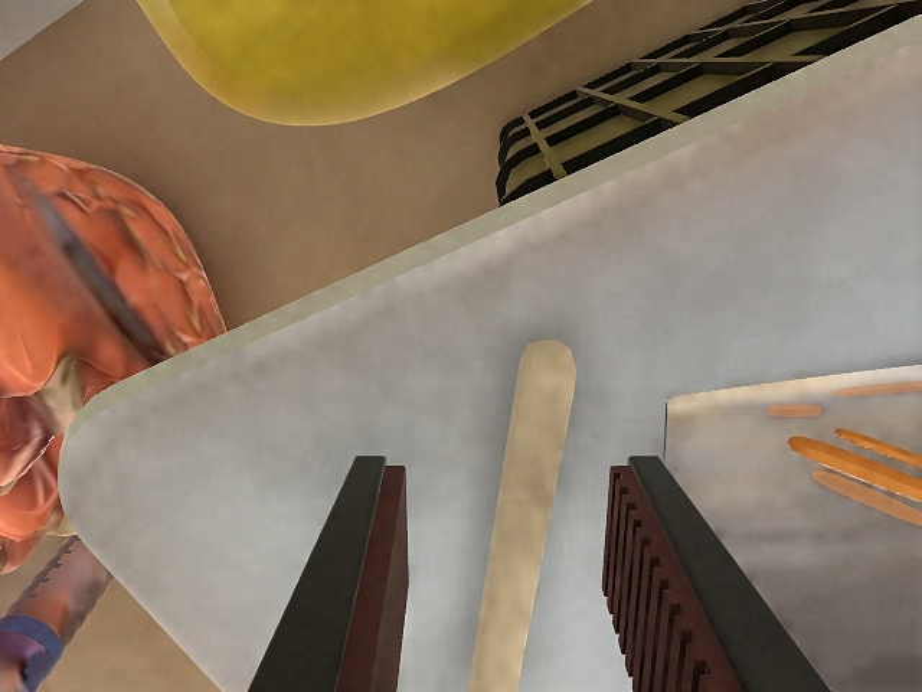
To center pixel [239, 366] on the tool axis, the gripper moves 4 centimeters to the left and 2 centimeters up.
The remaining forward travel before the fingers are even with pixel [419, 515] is 2 centimeters.
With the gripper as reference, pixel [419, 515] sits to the left.
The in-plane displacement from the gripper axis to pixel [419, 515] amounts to 1 centimeter to the left and 1 centimeter down.
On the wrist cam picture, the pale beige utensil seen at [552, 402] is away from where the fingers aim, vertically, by 2 centimeters up.
